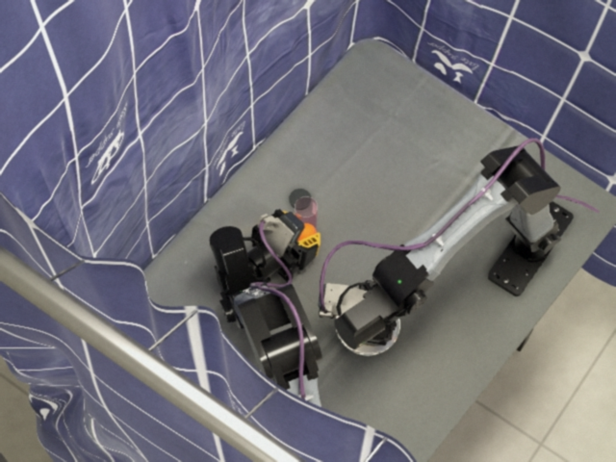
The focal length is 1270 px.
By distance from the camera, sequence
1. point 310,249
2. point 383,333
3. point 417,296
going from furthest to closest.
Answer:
point 310,249, point 383,333, point 417,296

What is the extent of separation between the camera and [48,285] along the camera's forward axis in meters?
0.955

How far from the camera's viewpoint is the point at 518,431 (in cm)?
294.5

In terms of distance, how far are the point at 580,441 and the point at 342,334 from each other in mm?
1142

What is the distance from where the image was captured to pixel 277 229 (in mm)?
2191

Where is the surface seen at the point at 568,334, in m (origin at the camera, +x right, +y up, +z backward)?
(0.624, -0.248, -3.048)

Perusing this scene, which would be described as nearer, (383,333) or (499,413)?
(383,333)

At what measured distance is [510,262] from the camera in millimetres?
2309

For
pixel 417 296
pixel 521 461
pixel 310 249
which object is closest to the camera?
pixel 417 296

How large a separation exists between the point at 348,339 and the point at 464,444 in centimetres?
103.9

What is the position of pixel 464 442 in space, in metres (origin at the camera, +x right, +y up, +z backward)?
(0.361, -0.487, -2.933)

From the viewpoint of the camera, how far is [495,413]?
2963 millimetres

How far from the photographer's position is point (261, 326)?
1907 millimetres

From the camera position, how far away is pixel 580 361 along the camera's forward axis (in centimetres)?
301.9

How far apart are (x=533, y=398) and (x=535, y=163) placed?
3.755 feet

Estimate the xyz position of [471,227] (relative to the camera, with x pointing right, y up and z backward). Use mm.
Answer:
(245, 5, -1909)

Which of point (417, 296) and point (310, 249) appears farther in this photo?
point (310, 249)

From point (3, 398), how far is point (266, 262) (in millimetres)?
1045

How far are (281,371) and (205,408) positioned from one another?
98.8 cm

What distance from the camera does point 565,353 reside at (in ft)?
9.932

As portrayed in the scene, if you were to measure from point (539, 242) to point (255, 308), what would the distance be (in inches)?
22.20

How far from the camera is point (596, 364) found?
3016 mm

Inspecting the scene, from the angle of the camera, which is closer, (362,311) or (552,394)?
(362,311)
